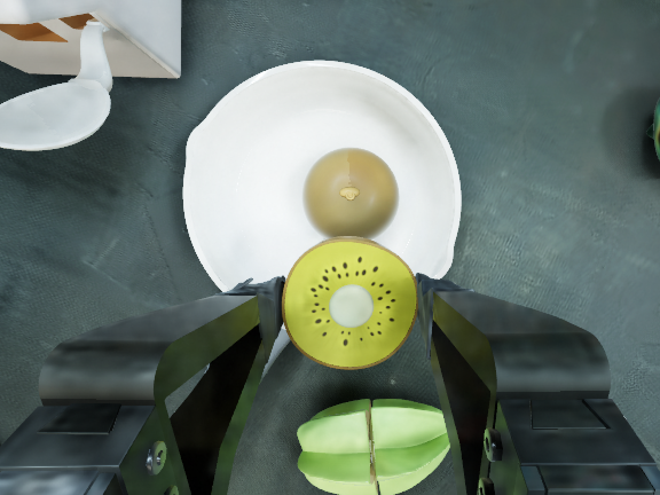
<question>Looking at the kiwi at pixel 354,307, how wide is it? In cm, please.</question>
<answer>4.5 centimetres or so.</answer>
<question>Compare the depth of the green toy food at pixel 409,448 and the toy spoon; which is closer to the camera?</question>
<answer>The toy spoon is closest.</answer>
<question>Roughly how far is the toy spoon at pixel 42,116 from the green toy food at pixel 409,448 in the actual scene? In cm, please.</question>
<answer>Somewhere around 18.6 centimetres.</answer>
